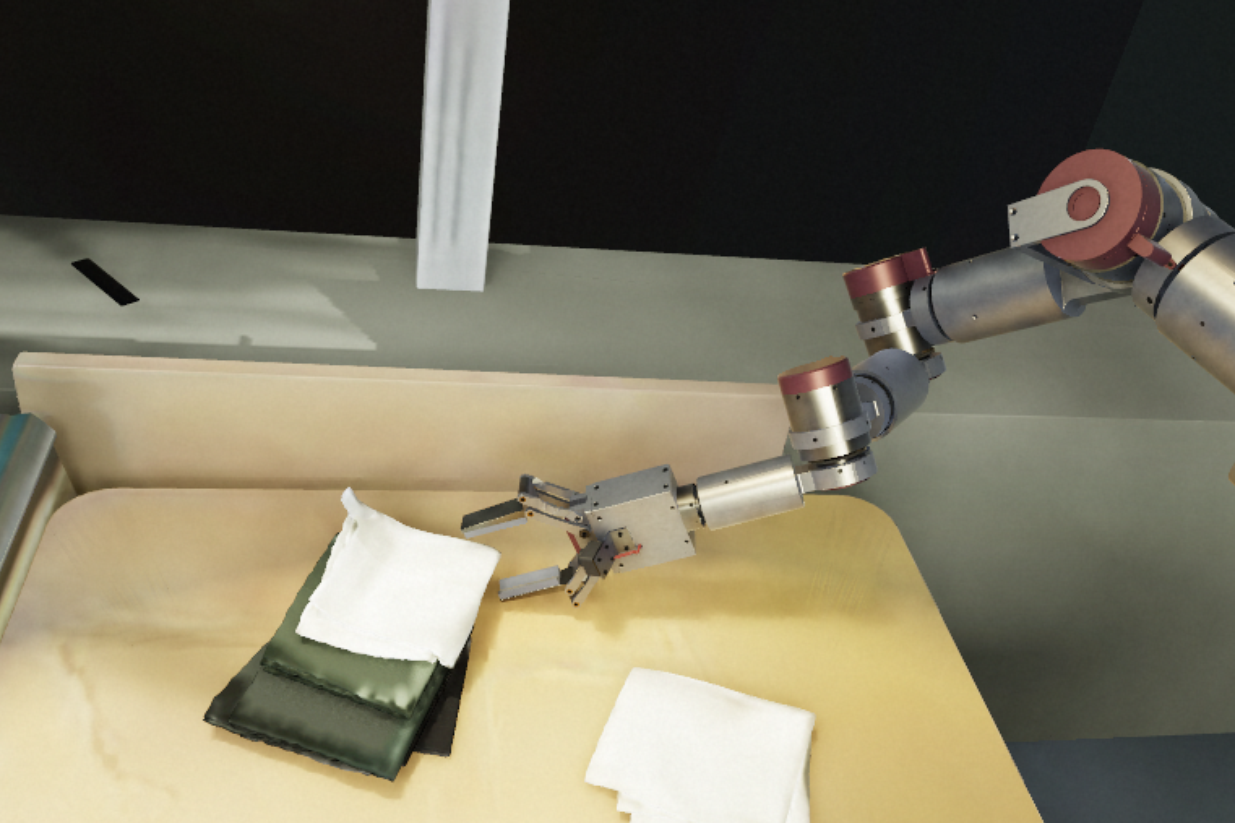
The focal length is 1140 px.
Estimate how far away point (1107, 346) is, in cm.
179.0
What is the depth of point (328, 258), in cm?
164.7
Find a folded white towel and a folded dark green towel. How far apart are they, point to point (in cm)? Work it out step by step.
Folded white towel: at (435, 591), depth ≈ 100.0 cm
Folded dark green towel: at (276, 711), depth ≈ 92.9 cm
Difference across the image ≈ 14.4 cm
Depth difference = 100.0 - 92.9 = 7.1 cm
Total distance = √(difference across the image² + depth difference²) = √(14.4² + 7.1²) = 16.1 cm
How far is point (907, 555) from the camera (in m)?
1.273
